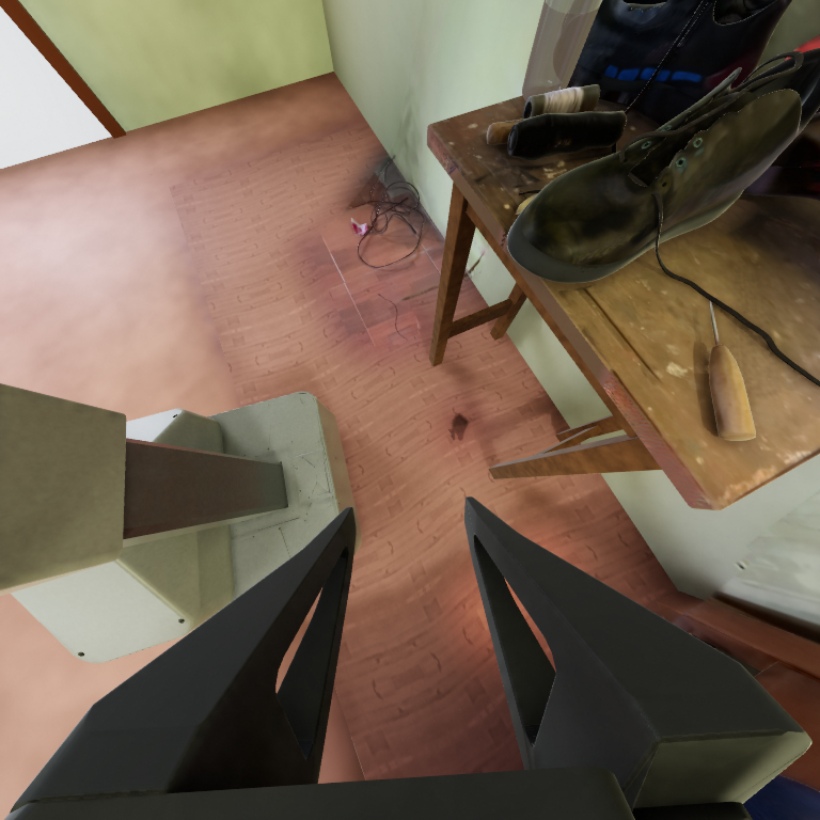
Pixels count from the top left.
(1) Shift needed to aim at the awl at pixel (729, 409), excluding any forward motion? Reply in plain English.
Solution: Translate 289 millimeters to the right and 2 millimeters up.
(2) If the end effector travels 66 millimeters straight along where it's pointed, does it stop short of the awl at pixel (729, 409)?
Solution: yes
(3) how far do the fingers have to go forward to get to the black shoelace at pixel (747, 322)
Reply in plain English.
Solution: Approximately 178 millimeters.
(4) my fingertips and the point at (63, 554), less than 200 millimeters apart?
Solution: no
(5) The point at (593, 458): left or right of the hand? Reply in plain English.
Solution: Right, judging by the image.
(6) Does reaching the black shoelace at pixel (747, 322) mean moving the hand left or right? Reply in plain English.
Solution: Right!
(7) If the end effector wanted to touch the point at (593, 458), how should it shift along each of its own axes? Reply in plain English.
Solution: The fingertips will meet the point at (593, 458) after a gripper-frame move of 294 millimeters to the right, 130 millimeters down and 243 millimeters forward.
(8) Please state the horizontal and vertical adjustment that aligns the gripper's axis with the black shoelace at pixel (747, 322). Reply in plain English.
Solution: Aligning the claw with the black shoelace at pixel (747, 322) in the gripper's own frame takes 355 millimeters to the right and 73 millimeters up.
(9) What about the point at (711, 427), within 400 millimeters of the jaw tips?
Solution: yes
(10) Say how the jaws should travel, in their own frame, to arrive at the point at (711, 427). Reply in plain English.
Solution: In the end effector's own frame, reaching the point at (711, 427) takes a move of 287 millimeters to the right, 18 millimeters down and 119 millimeters forward.
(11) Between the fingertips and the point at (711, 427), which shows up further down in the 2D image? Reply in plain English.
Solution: In the 2D image, the fingertips appear further down.
